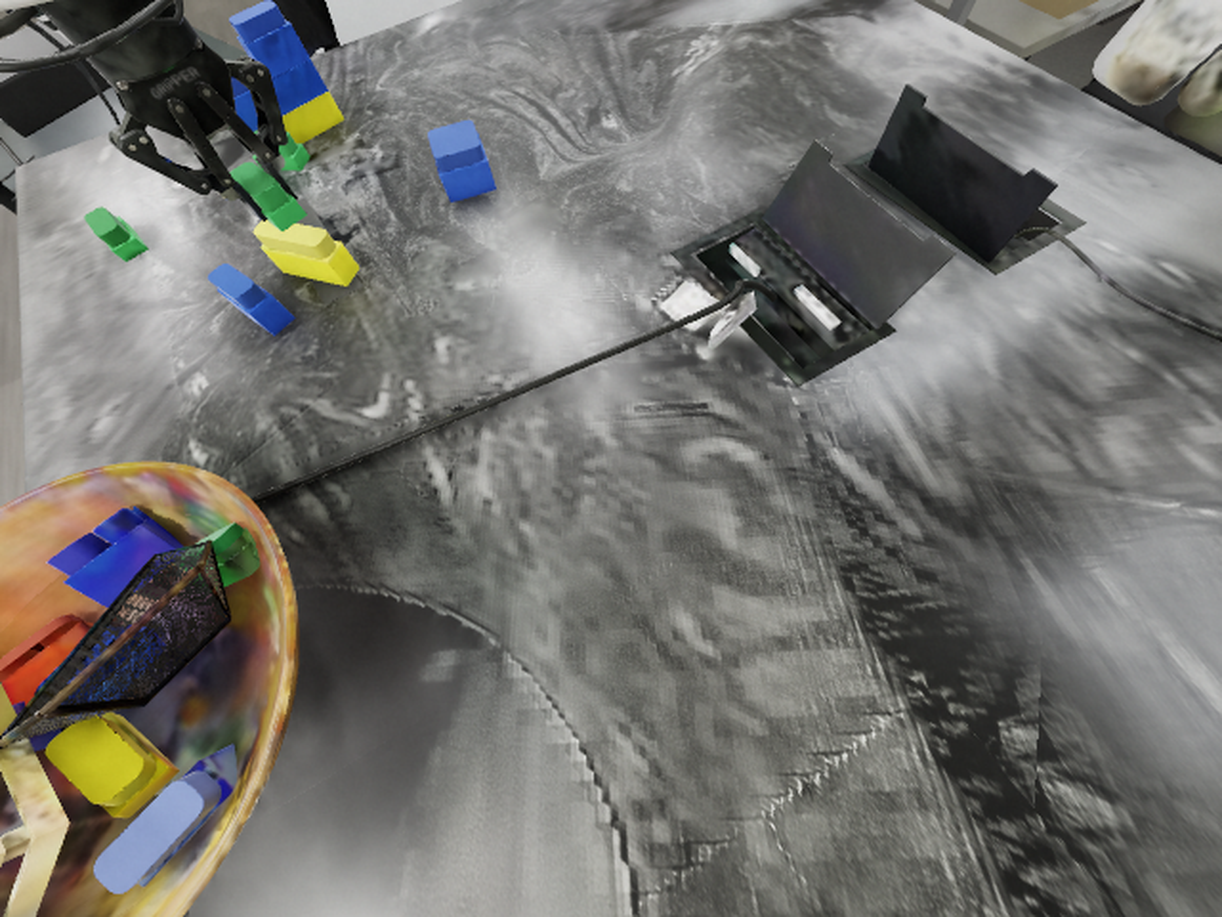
The 3D distance between the yellow block at (300, 251) and the green block at (285, 216) comes to 0.07 m.
The blue block at (130, 849) lies at roughly 0.27 m from the camera.
The blue square block at (457, 172) has a width of 0.06 m.
Relative to the camera, the yellow block at (300, 251) sits at a depth of 0.52 m.
